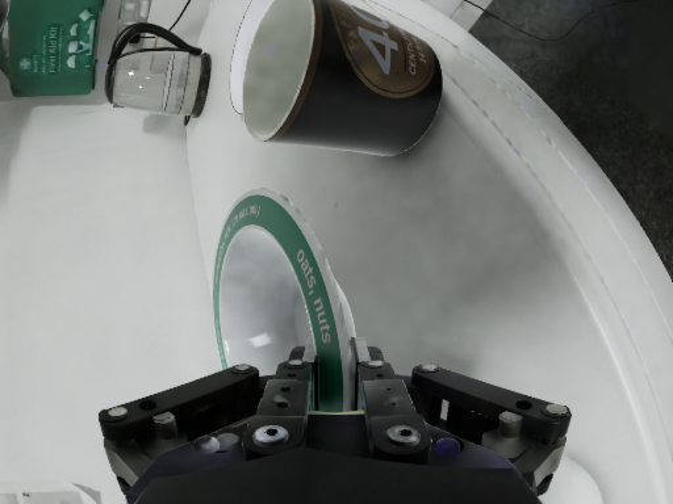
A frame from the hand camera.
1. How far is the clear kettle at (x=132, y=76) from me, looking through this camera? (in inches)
In this image, the depth of the clear kettle at (x=132, y=76) is roughly 21.9 inches.
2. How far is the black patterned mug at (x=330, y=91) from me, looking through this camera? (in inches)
In this image, the depth of the black patterned mug at (x=330, y=91) is roughly 5.6 inches.
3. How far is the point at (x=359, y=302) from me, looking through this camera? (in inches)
In this image, the depth of the point at (x=359, y=302) is roughly 10.1 inches.
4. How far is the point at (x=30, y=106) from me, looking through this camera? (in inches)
In this image, the depth of the point at (x=30, y=106) is roughly 25.2 inches.
